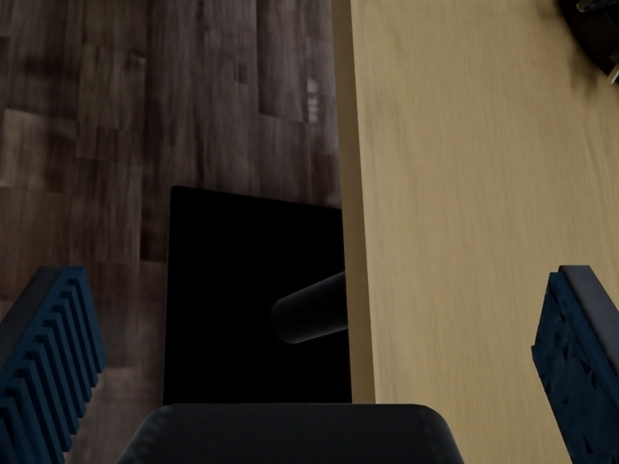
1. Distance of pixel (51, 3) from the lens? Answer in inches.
41.1 inches
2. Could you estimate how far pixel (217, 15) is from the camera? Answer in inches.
46.5 inches
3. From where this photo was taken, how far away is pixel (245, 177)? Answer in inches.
44.1 inches
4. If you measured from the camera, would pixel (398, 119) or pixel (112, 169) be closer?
pixel (398, 119)
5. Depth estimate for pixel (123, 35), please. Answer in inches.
42.8 inches
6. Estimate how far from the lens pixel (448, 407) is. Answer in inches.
11.7 inches
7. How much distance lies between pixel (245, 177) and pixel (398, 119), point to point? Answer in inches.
31.7 inches
